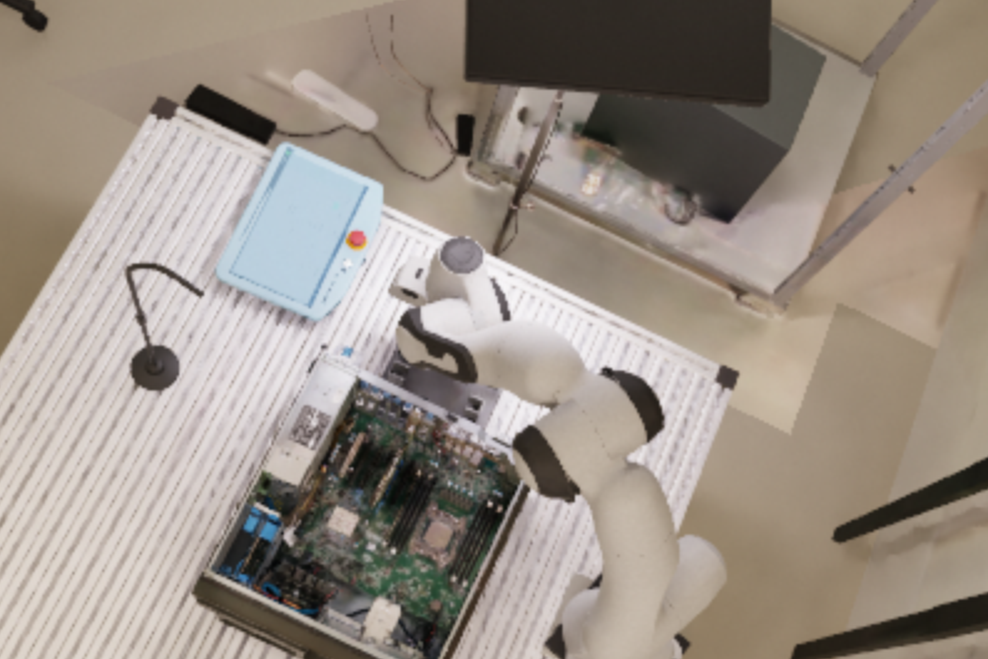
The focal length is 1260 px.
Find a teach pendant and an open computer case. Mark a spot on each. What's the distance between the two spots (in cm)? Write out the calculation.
Teach pendant: at (299, 272), depth ~ 227.0 cm
Open computer case: at (394, 650), depth ~ 206.7 cm
Difference across the image ~ 67.5 cm
Depth difference = 227.0 - 206.7 = 20.3 cm
Distance = sqrt(difference across the image**2 + depth difference**2) = sqrt(67.5**2 + 20.3**2) = 70.5 cm
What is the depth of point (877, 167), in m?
3.44
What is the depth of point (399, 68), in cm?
321.9
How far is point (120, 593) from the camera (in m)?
2.10
